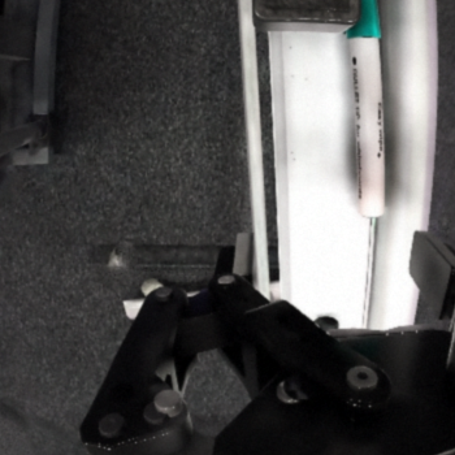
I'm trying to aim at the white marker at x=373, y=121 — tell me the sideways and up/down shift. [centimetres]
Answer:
right 3.0 cm, up 4.8 cm
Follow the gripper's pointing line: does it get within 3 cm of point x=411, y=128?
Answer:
nope
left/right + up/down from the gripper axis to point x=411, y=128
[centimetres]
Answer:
right 5.2 cm, up 4.7 cm
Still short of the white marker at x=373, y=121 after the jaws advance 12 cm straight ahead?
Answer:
nope
